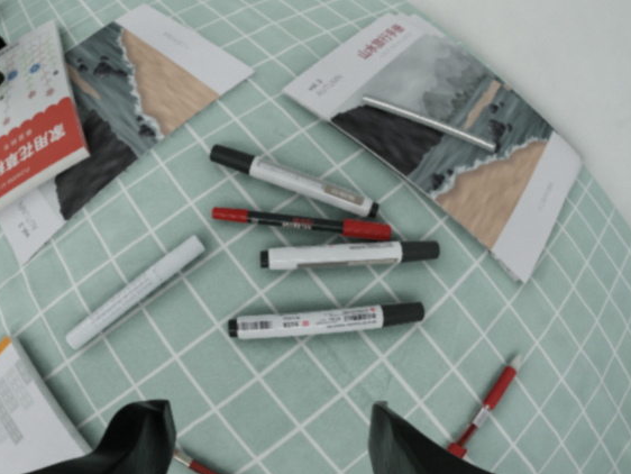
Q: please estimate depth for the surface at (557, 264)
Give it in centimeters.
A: 31.1
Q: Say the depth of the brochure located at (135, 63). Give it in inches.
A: 13.0
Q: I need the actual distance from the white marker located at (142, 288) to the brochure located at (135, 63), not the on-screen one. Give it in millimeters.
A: 247
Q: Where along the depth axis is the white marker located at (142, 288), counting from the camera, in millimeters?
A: 243
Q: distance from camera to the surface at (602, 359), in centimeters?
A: 28.3
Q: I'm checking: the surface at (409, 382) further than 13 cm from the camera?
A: Yes
